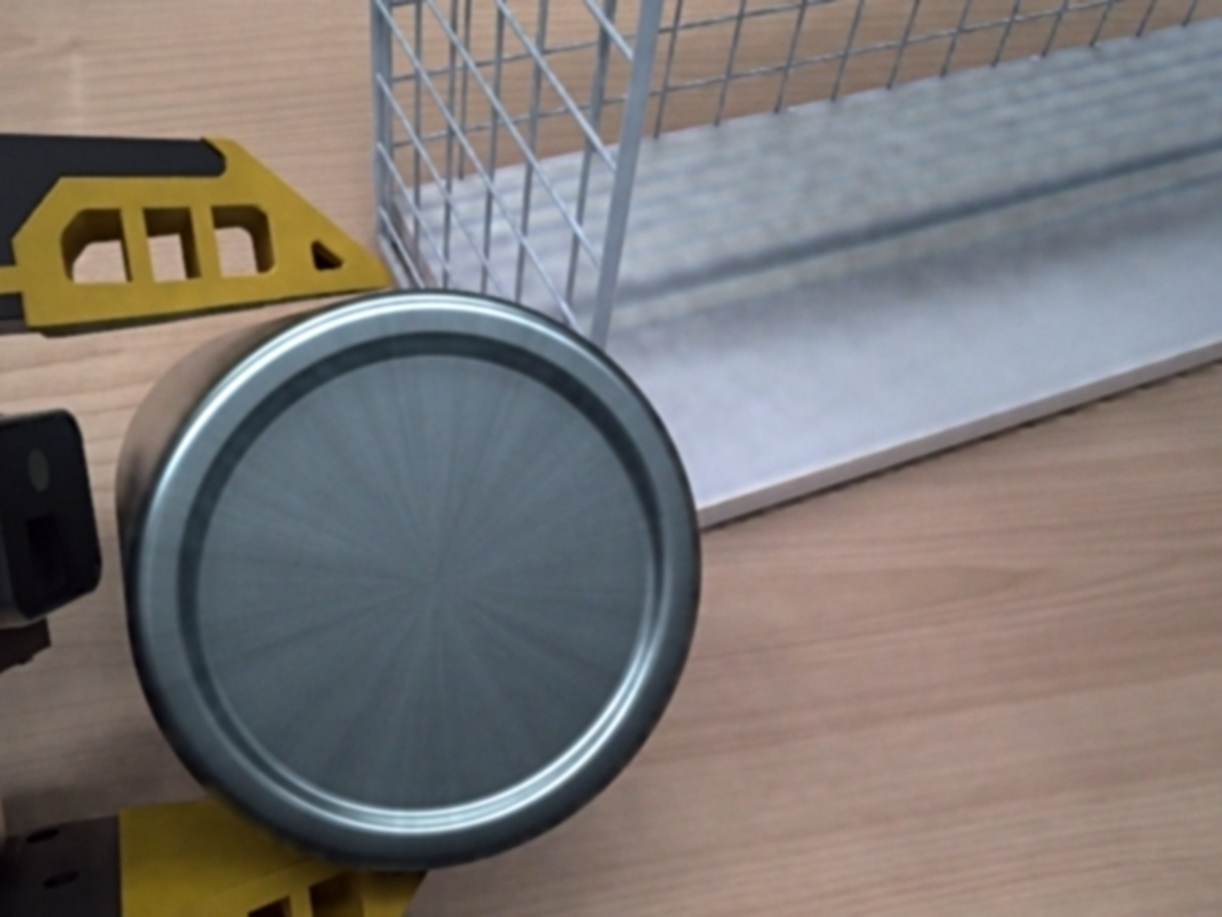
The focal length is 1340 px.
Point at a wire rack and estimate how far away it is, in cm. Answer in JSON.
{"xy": [629, 156], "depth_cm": 26.0}
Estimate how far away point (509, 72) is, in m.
0.52
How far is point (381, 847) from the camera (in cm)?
19.5
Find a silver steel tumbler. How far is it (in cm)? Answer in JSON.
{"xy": [379, 569], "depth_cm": 19.4}
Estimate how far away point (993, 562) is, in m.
0.40
